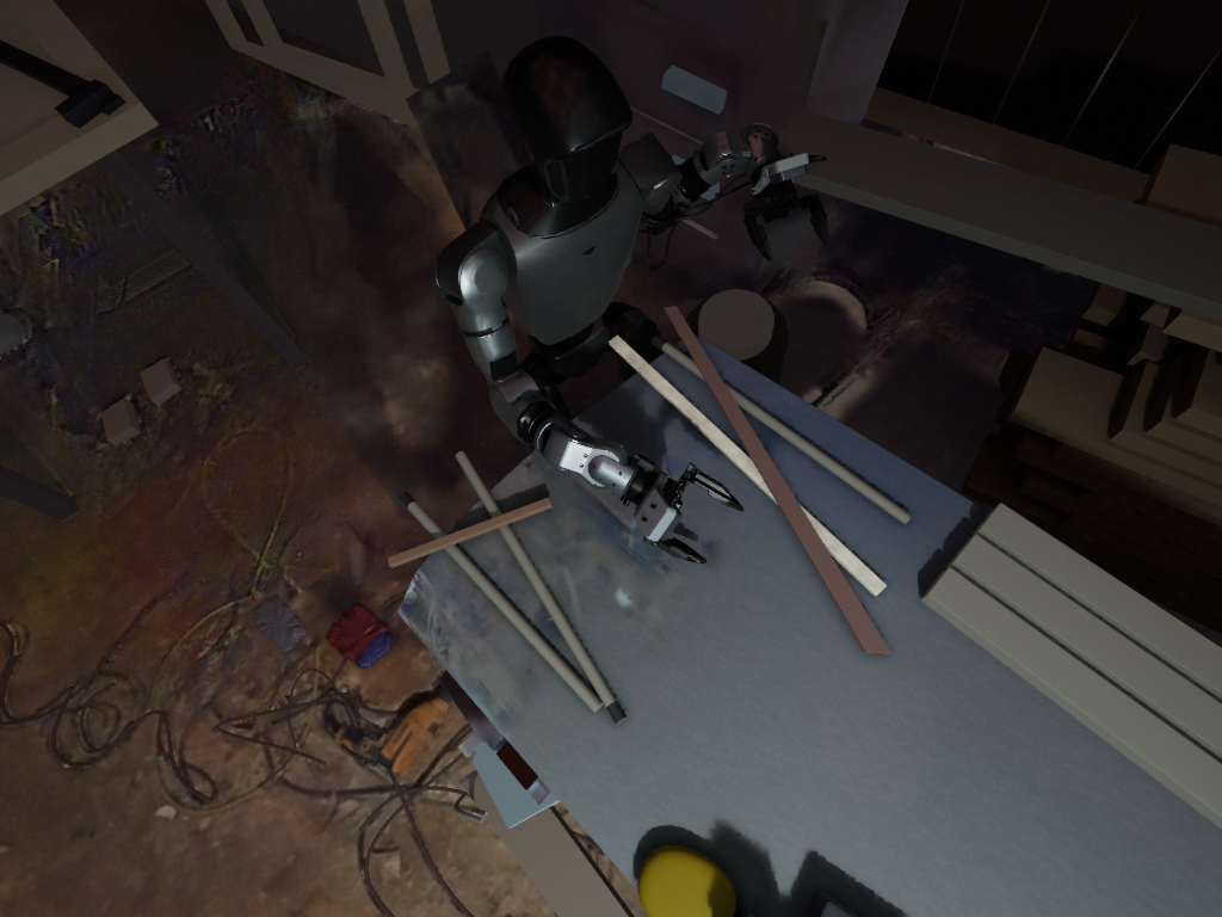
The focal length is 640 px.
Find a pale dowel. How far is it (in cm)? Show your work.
Location: (452, 551)
Edges: (449, 547), (599, 708)
Span in pixels = √((599 - 449)² + (708 - 547)²) = 220 px
Physical span ≈ 30.9 cm
Distance = focal length × physical span / span in pixels = 640 × 30.9 / 220 = 89.9 cm
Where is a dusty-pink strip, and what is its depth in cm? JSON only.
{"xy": [876, 641], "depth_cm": 80.4}
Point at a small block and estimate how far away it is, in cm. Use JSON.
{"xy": [156, 374], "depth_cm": 201.6}
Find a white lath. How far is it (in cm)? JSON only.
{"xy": [658, 381], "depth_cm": 101.8}
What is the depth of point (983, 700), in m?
0.776
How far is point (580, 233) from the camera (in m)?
0.817
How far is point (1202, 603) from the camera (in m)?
1.522
